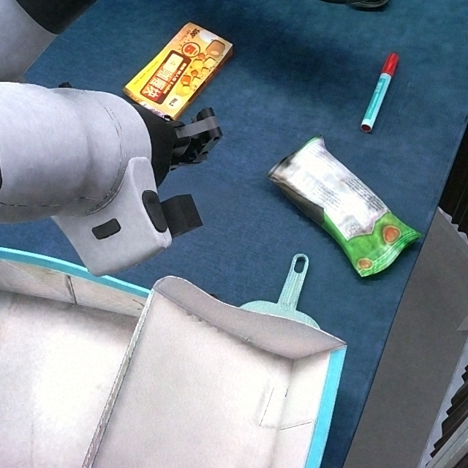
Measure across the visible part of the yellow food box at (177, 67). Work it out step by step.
Actual size ~ 7.8 cm
Edges: (160, 52), (202, 89)
Apparent size = sqrt((202 - 160)**2 + (89 - 52)**2) = 56 px
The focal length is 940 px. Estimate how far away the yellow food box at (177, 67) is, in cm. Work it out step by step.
Depth = focal length * actual size / apparent size = 940 * 7.8 / 56 = 130.9 cm
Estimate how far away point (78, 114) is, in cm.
59.5
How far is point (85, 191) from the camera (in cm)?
61.3
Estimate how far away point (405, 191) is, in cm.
123.5
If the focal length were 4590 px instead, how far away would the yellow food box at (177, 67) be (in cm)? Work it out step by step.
Depth = focal length * actual size / apparent size = 4590 * 7.8 / 56 = 639.3 cm
